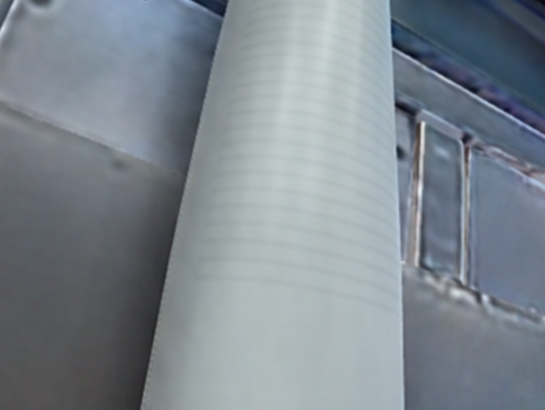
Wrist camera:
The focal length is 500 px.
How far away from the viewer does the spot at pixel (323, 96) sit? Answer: 116 mm.
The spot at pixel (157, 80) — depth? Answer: 156 mm.
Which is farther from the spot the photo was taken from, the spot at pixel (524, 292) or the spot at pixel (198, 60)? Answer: Looks like the spot at pixel (524, 292).
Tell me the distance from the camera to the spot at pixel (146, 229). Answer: It's 131 mm away.
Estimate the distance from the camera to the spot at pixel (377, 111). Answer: I'd say 124 mm.
